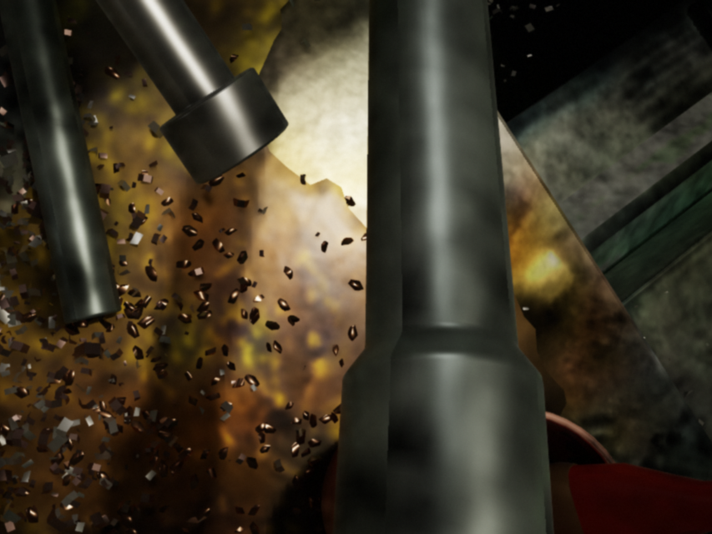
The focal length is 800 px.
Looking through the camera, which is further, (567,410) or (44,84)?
(567,410)

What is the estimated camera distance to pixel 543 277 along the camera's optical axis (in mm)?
245

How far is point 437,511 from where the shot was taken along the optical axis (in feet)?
0.281

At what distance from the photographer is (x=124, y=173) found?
21.9cm

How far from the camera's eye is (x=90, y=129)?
0.714 feet

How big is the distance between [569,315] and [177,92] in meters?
0.175

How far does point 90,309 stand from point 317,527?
86 mm

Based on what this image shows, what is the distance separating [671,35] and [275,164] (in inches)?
9.49

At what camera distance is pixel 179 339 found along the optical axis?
0.219 m

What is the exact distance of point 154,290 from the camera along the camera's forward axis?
21.9 centimetres

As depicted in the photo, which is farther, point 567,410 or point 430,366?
point 567,410

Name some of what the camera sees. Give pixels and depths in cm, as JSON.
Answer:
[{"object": "long metal cylinder", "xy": [77, 236], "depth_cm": 20.3}]

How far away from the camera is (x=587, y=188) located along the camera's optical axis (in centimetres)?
35.9

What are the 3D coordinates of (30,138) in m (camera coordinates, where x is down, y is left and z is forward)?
(-0.032, 0.082, 0.205)

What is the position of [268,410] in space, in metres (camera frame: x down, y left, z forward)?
(0.040, 0.024, 0.223)

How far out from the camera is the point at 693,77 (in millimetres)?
377

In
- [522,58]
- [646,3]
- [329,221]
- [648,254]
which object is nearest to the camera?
[329,221]

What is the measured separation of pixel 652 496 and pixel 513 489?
9.1cm
